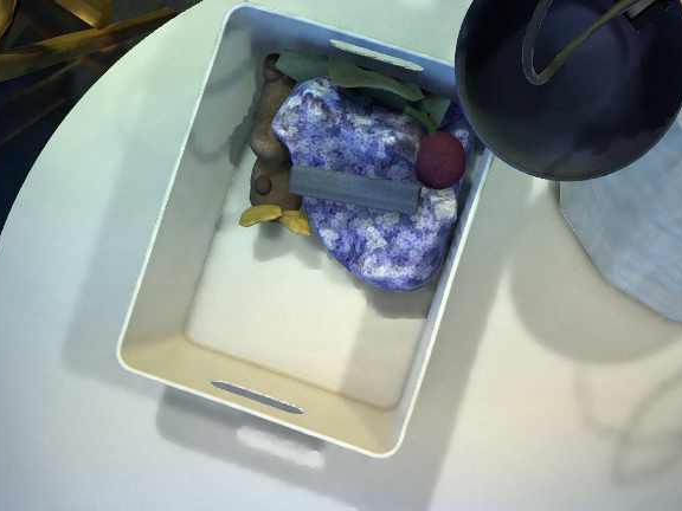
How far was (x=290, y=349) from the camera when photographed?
1.089 metres

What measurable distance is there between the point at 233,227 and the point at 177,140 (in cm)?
12.4

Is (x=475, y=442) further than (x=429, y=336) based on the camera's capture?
Yes

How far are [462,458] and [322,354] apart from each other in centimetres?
19.1

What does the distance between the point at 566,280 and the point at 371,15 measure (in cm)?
36.8

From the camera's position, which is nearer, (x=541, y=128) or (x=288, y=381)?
(x=541, y=128)

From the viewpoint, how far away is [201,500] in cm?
110.3

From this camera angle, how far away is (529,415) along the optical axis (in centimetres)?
104.8

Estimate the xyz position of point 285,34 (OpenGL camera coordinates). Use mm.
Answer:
(-57, 230, -1006)

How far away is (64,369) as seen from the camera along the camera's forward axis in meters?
1.135

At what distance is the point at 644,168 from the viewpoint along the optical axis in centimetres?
88.3

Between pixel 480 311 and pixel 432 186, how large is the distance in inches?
6.38

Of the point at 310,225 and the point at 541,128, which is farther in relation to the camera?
the point at 310,225

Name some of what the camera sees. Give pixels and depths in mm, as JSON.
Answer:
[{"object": "dark blue box", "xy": [403, 193], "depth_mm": 957}]

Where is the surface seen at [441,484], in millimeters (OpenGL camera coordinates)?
(110, -251, -1060)

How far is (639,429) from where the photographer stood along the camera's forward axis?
102.9 cm

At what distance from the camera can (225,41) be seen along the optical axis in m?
0.954

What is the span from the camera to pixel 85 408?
1.129 metres
